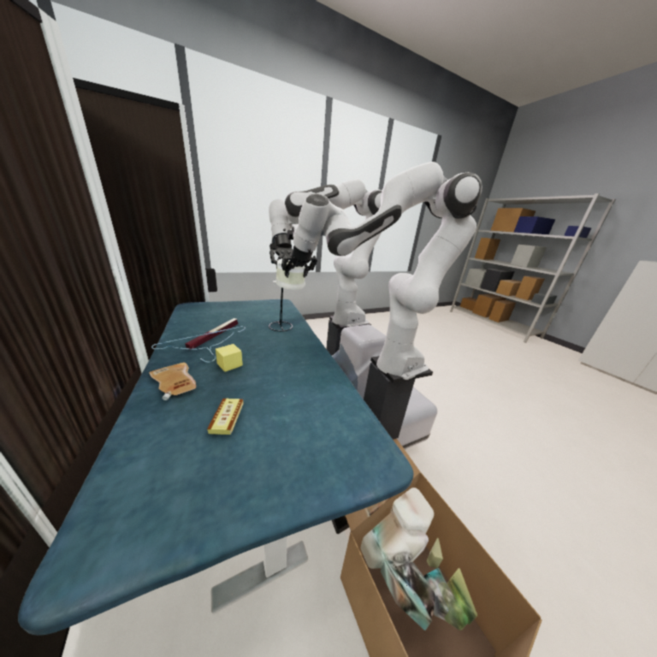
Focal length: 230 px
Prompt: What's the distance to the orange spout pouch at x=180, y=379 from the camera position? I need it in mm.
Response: 800

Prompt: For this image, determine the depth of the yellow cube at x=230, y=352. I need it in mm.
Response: 893

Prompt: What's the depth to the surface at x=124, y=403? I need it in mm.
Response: 1036

